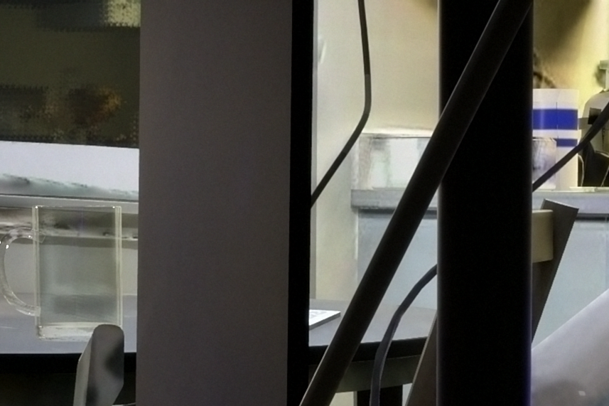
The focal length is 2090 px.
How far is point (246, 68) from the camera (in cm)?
73.1
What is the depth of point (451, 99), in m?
0.287
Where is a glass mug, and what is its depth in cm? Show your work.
Location: (73, 311)
Edges: (58, 205), (58, 341)
Size in pixels = 341 − 205 = 136 px
Real size ≈ 15.3 cm
Distance = focal length × real size ÷ size in pixels = 2090 × 15.3 ÷ 136 = 235.1 cm
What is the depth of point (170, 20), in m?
0.897
